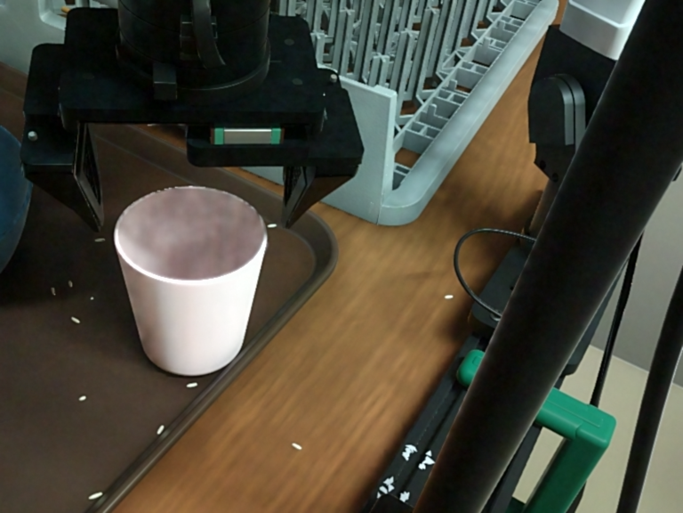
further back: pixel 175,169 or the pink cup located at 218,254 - Pixel 175,169
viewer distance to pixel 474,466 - 25.0 centimeters
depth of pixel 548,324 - 20.1 centimeters
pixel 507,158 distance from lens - 63.2 centimeters
